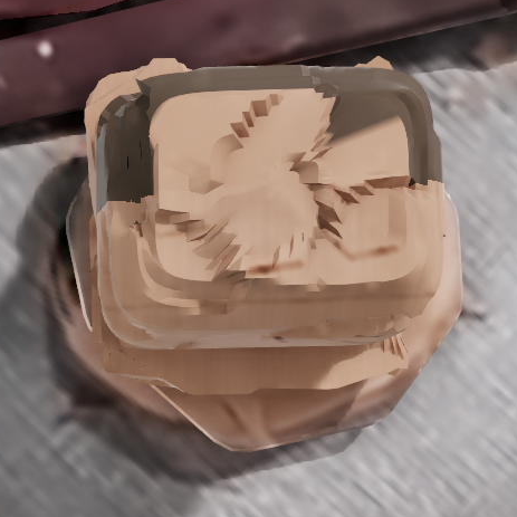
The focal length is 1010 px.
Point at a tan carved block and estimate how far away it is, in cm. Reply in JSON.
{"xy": [264, 266], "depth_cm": 15.4}
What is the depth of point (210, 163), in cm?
15.4
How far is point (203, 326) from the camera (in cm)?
16.5
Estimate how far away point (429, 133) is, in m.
0.161
